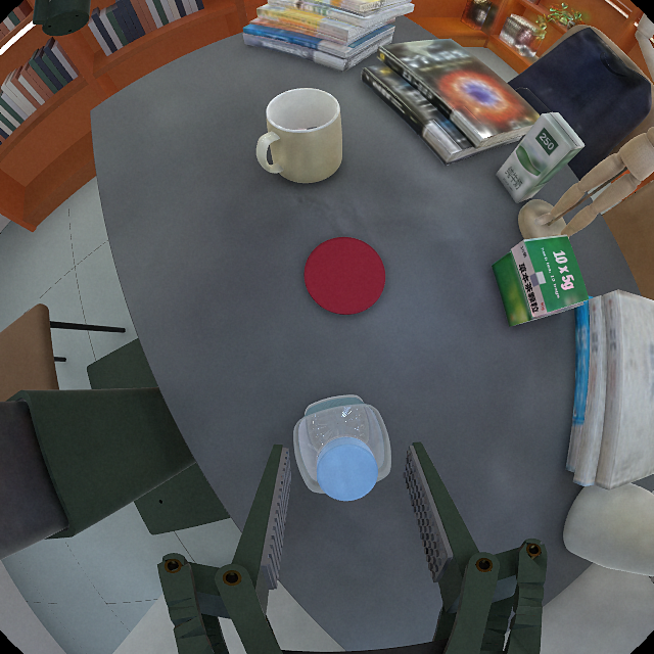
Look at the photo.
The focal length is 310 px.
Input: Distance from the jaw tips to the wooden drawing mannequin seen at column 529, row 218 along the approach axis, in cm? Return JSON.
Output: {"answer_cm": 23}
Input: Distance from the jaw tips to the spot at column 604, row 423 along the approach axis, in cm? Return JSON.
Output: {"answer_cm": 8}
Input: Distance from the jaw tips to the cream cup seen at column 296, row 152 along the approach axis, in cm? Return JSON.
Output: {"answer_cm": 21}
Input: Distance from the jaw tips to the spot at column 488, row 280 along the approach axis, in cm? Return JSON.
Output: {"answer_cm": 21}
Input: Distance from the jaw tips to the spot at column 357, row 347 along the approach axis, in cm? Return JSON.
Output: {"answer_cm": 18}
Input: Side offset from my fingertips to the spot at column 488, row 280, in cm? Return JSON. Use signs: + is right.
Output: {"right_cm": 18}
